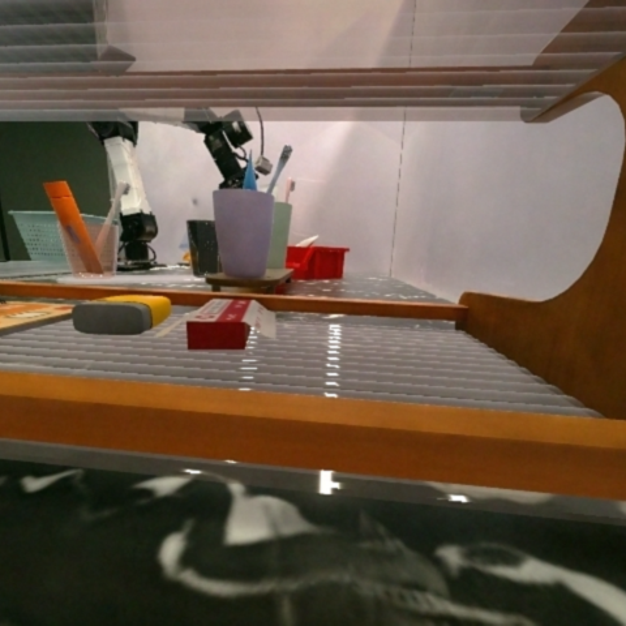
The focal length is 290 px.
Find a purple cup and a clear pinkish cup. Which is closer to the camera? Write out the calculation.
Purple cup: at (243, 252), depth ≈ 36.0 cm
Clear pinkish cup: at (95, 239), depth ≈ 47.6 cm
Depths: 36.0 < 47.6
Closer to the camera: purple cup
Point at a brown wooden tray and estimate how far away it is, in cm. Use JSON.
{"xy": [215, 281], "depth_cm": 36.0}
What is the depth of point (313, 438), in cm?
6.2
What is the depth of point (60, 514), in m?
0.070
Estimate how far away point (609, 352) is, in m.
0.106
